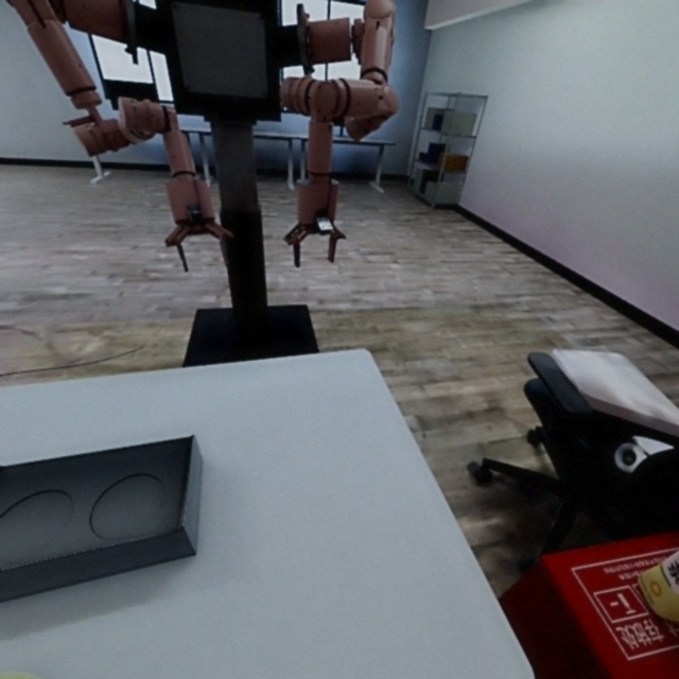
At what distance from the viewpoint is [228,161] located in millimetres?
1019

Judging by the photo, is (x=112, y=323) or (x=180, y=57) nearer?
(x=180, y=57)

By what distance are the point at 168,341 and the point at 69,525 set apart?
174.3cm

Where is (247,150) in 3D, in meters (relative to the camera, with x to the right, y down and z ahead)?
(-0.284, -0.587, 1.012)

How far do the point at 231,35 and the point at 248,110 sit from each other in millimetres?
159

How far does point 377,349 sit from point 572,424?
1134 millimetres

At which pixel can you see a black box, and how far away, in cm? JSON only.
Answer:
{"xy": [75, 503], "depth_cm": 40.5}

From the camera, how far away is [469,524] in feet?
4.031

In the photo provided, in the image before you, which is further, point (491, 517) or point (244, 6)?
point (491, 517)

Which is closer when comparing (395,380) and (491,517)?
(491,517)

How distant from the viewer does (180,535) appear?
0.390 m

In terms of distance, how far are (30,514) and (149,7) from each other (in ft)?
3.701

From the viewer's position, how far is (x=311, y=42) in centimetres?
89.0

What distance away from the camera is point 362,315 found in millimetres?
2354

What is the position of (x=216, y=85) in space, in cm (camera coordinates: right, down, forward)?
(-33.1, -68.7, 88.3)

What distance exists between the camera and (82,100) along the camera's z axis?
781 mm

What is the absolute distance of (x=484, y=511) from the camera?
1.272 meters

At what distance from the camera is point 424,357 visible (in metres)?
2.023
